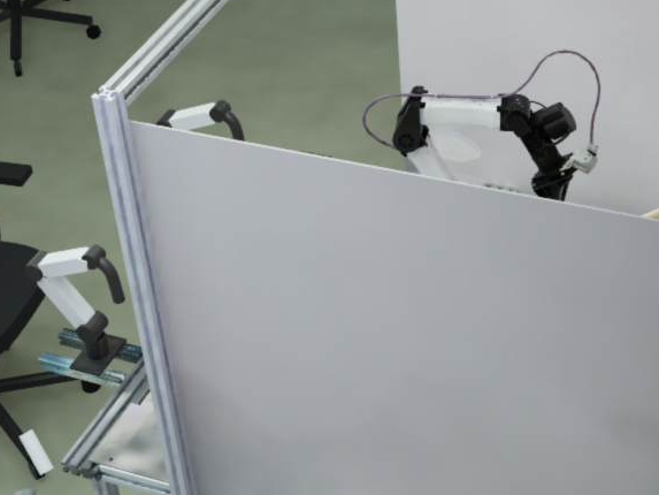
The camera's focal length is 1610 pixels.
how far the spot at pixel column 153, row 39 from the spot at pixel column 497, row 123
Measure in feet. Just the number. 3.4
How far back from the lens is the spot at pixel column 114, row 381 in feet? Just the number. 11.9
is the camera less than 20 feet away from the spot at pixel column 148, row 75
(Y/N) Y
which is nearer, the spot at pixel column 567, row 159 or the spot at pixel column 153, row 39 spot at pixel column 153, row 39
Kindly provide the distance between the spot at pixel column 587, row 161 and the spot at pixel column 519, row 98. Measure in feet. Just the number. 0.7
